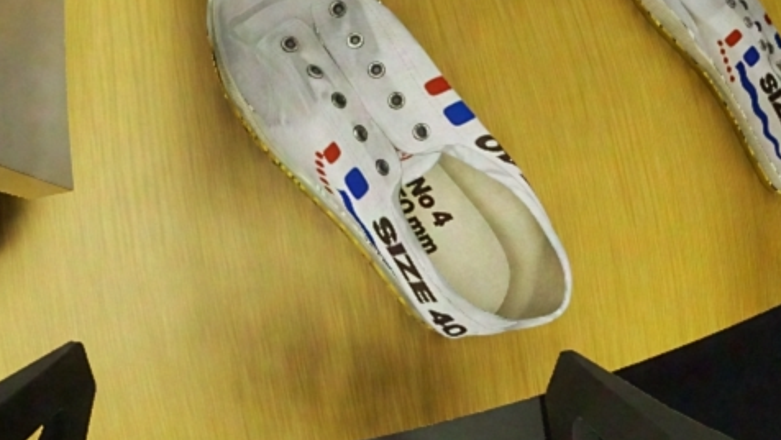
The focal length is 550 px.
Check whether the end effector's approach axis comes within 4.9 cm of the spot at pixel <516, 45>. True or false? false
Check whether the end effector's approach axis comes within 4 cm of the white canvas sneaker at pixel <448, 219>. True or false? false
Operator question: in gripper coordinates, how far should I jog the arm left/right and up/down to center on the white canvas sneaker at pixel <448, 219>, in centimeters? right by 6.4; down by 5.4
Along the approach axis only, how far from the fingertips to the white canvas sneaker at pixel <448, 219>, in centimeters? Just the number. 16.6
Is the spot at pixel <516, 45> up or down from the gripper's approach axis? up
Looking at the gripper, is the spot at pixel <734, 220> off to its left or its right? right
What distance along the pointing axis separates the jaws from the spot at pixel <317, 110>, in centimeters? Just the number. 16.5
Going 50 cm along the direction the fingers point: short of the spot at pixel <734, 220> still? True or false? false
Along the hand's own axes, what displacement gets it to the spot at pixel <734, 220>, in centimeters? right by 29.0; down by 7.3; forward by 19.8
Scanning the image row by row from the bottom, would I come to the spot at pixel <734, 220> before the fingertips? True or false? false
